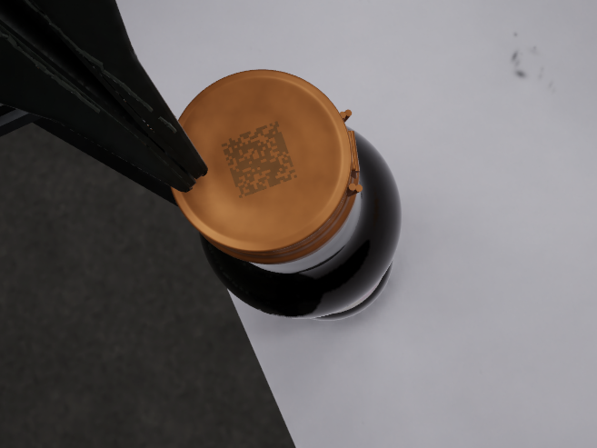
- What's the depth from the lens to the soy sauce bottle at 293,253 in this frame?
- By my estimate, the soy sauce bottle at 293,253 is 171mm from the camera.
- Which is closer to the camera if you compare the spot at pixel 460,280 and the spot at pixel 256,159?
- Of the spot at pixel 460,280 and the spot at pixel 256,159, the lower depth value goes to the spot at pixel 256,159.
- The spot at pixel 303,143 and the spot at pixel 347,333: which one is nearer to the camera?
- Between the spot at pixel 303,143 and the spot at pixel 347,333, the one that comes first in depth is the spot at pixel 303,143.
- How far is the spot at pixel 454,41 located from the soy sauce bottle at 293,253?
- Straight-line distance, the spot at pixel 454,41 to the soy sauce bottle at 293,253: 266mm.
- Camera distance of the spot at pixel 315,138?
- The spot at pixel 315,138 is at a depth of 161mm.
